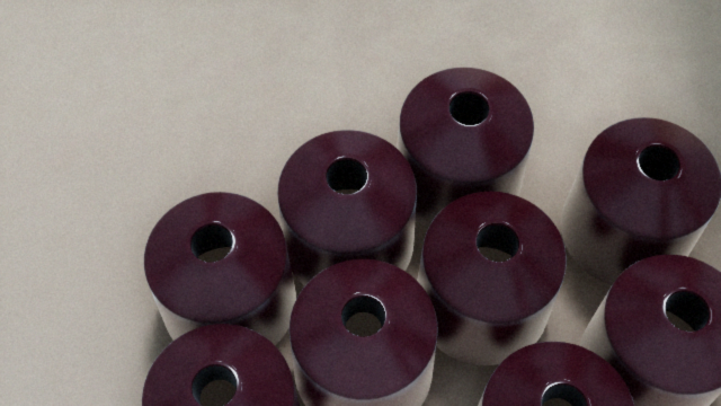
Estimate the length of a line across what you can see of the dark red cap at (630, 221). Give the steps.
Physical size ≈ 3.9 cm
Edge pixels: (601, 280), (679, 125)
Size in the image = sqrt((679 - 601)^2 + (280 - 125)^2) = 174 px
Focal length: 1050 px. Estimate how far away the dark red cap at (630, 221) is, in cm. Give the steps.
Distance = focal length * physical size / size in the image = 1050 * 3.9 / 174 = 23.5 cm
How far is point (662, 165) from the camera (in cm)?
22.4
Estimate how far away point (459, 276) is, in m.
0.209
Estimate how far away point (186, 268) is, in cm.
20.9
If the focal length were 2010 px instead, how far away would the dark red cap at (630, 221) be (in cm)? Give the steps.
Distance = focal length * physical size / size in the image = 2010 * 3.9 / 174 = 45.1 cm
